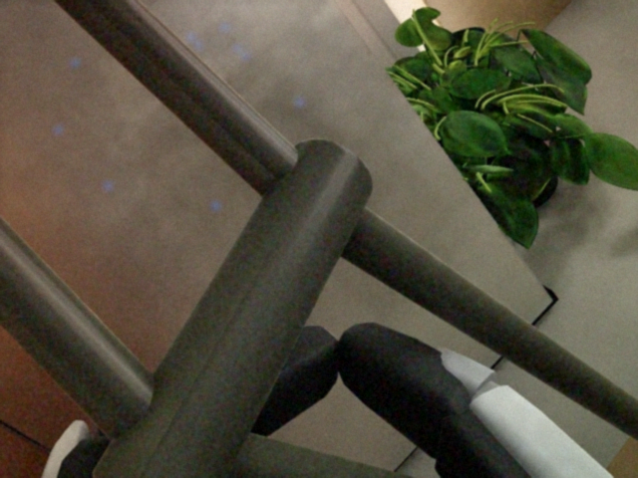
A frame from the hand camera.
[request] Tell me the distance from the viewpoint to the green leafy plant at (500, 163).
[reply] 114.8 cm
[request] Tell me the distance from the viewpoint to the spot at (187, 446).
[reply] 7.4 cm
[request] Tell me the distance from the viewpoint to the spot at (225, 95).
[reply] 9.6 cm
[request] Tell me the distance from the viewpoint to the spot at (198, 87).
[reply] 9.5 cm
[request] Tell me the distance from the viewpoint to the spot at (195, 44).
[reply] 81.4 cm
[request] Tell me the distance from the viewpoint to the spot at (83, 52).
[reply] 76.8 cm
[request] Guess how far the spot at (501, 40) is from the lens.
[reply] 135.6 cm
[request] Tell me the distance from the viewpoint to the spot at (261, 166).
[reply] 9.6 cm
